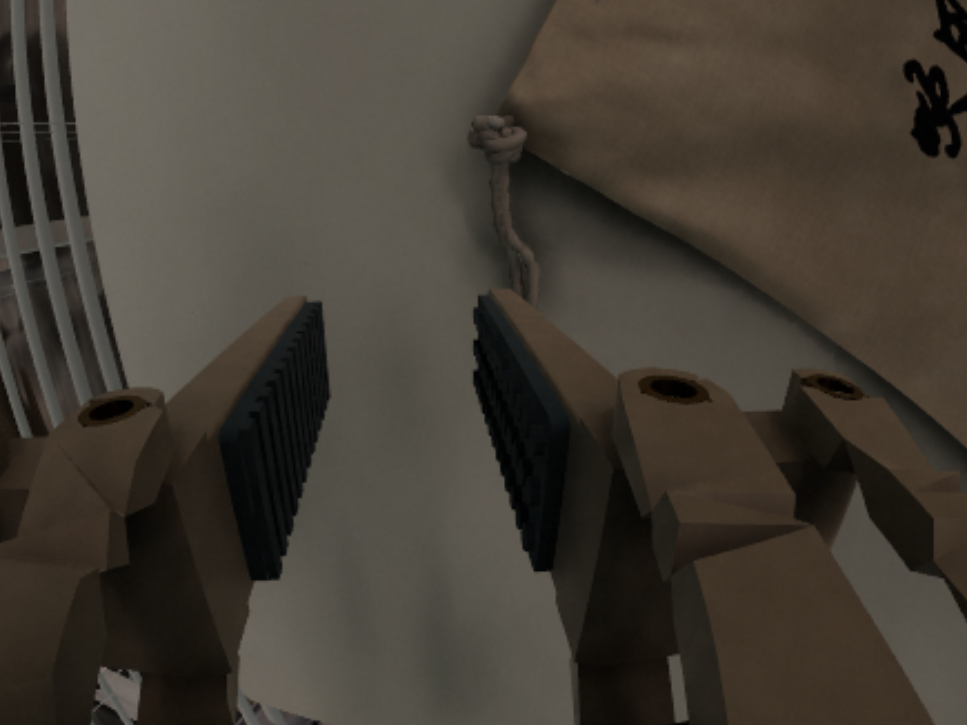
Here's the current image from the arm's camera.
**Question:** Pixel (434, 545), left or right of the fingertips, and how much?
**Answer:** Laterally, pixel (434, 545) lies away from the gripper tips by 1.4 centimeters right.

**Question:** tcp to pixel (870, 561) along the approach axis, how far
**Answer:** To be level with pixel (870, 561), the gripper must still advance 2.2 centimeters.

**Question:** Need the left-right offset of pixel (487, 156) wrt the fingertips.
**Answer:** Lining my fingers up with pixel (487, 156) takes a sideways move of 2.5 centimeters right.

**Question:** Right or left: which way to slide the gripper toward pixel (870, 561)?
**Answer:** For alignment with pixel (870, 561), the direction of travel is right.

**Question:** Along the tool's pointing axis, how far past the tip is pixel (434, 545)?
**Answer:** The forward offset of pixel (434, 545) from the gripper's fingertips along the tool axis is 9.5 centimeters.

**Question:** Report pixel (870, 561)'s offset above or below the gripper's aim line in the gripper's own frame.
**Answer:** From the hand camera's perspective, pixel (870, 561) is offset from the gripper centerline by 8.7 centimeters down.

**Question:** In the wrist cam view, is pixel (434, 545) up or down from where the gripper points, and by how much?
**Answer:** The TCP, moving up or down in the tool frame to center on pixel (434, 545), needs to go 12.1 centimeters down.

**Question:** How much farther forward along the approach axis is pixel (487, 156) than the fingertips?
**Answer:** Along where the gripper points, the separation between its tips and pixel (487, 156) is 6.5 centimeters.

